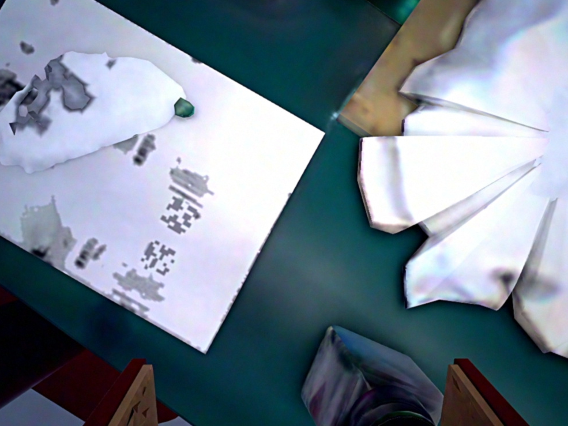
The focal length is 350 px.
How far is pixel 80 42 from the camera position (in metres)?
0.273

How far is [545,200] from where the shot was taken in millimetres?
244

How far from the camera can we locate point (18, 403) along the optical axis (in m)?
1.049

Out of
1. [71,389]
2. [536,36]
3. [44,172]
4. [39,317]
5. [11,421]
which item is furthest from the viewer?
[11,421]

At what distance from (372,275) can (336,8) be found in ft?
0.695

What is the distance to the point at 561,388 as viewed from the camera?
0.904 ft

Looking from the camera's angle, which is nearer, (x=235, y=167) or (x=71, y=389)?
(x=235, y=167)

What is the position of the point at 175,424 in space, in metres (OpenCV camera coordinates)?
(-0.325, 0.634, 1.053)

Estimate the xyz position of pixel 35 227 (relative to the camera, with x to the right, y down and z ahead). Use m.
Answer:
(-0.192, 0.012, 0.271)

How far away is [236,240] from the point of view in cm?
27.2

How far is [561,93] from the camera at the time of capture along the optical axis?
239mm

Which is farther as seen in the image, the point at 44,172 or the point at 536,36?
the point at 44,172

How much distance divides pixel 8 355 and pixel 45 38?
1.228ft

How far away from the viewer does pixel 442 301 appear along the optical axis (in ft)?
0.904

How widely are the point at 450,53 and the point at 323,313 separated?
22.0 cm

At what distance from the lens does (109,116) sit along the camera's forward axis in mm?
265

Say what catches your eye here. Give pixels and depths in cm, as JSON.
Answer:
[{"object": "bottle", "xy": [327, 383], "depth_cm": 22.7}, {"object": "stained white paper", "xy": [155, 213], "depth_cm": 27.2}]

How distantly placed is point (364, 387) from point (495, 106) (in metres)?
0.205
